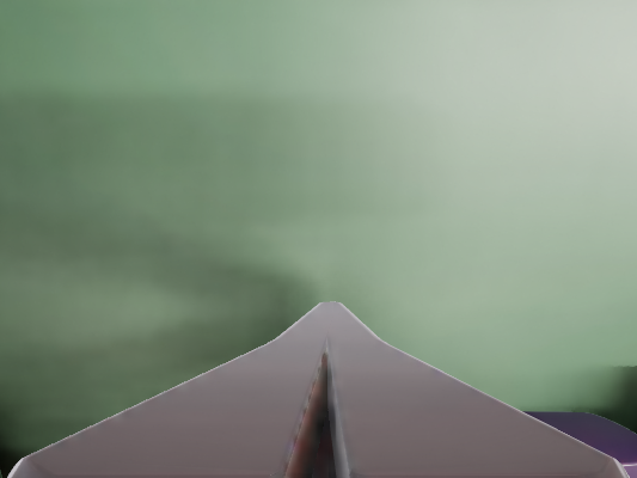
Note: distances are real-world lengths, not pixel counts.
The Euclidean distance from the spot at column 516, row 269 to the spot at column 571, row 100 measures 3.3 cm.
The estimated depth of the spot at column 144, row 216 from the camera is 11.8 cm.
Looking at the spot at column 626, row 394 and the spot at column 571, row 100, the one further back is the spot at column 626, row 394.
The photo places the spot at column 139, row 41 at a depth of 10.5 cm.
